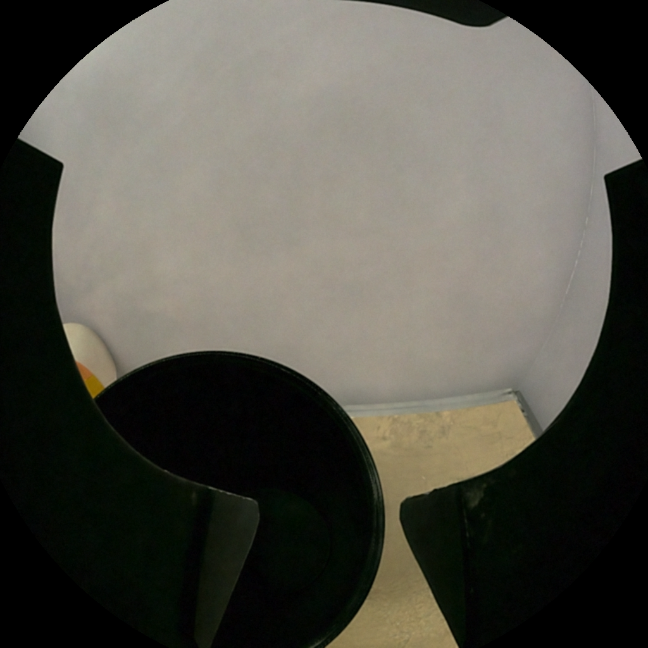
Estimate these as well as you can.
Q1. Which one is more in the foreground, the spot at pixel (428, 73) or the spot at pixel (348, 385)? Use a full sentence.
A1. The nearer to the camera, of the spot at pixel (428, 73) and the spot at pixel (348, 385), is the spot at pixel (428, 73).

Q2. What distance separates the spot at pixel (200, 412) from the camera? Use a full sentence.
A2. The spot at pixel (200, 412) appears at a camera distance of 21.9 cm.

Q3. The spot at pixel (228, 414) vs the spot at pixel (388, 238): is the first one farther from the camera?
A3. no

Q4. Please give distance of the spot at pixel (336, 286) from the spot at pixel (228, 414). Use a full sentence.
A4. As the crow flies, the spot at pixel (336, 286) to the spot at pixel (228, 414) is 22.3 cm.

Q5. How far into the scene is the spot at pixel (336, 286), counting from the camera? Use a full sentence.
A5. The spot at pixel (336, 286) appears at a camera distance of 35.0 cm.

